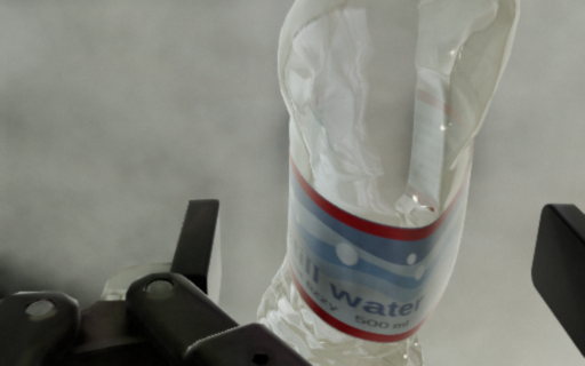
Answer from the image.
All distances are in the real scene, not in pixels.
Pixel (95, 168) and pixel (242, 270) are 6.1 cm apart.
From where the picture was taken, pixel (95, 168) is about 19.5 cm away.
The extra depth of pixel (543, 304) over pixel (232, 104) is 6.3 cm.
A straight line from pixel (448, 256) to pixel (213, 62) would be 7.6 cm long.
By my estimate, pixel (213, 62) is 17.4 cm from the camera.
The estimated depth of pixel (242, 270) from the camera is 22.7 cm.
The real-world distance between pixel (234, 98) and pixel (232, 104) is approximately 0.2 cm.
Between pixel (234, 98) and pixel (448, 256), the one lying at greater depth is pixel (234, 98).
